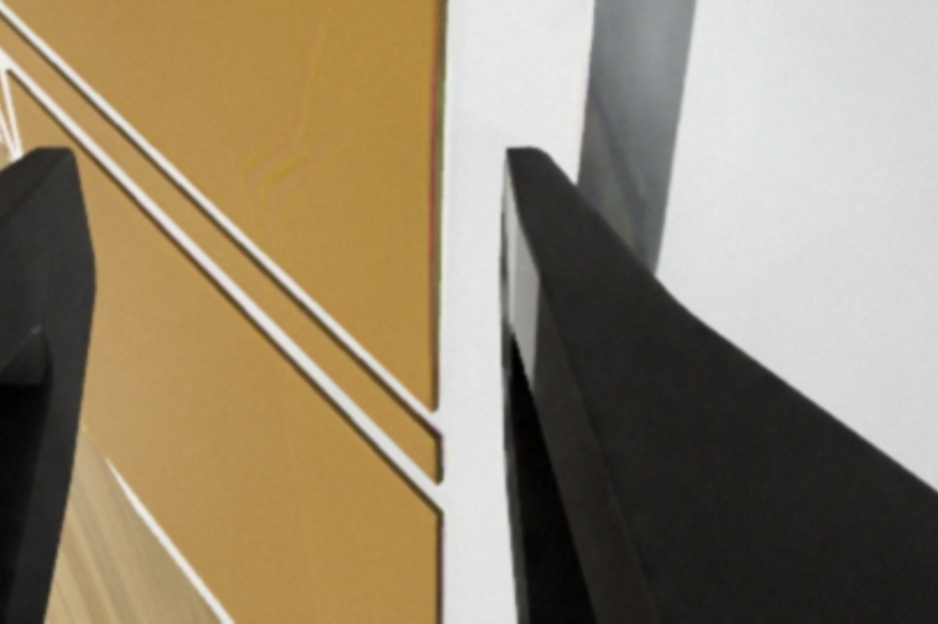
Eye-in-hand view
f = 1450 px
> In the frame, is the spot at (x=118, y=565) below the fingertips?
yes
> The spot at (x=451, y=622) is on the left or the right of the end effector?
right
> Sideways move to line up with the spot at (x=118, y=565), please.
left by 9.4 centimeters
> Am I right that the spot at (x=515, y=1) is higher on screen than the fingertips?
yes
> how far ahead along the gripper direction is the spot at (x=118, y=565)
21.6 centimeters
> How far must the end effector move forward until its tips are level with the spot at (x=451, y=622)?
5.4 centimeters
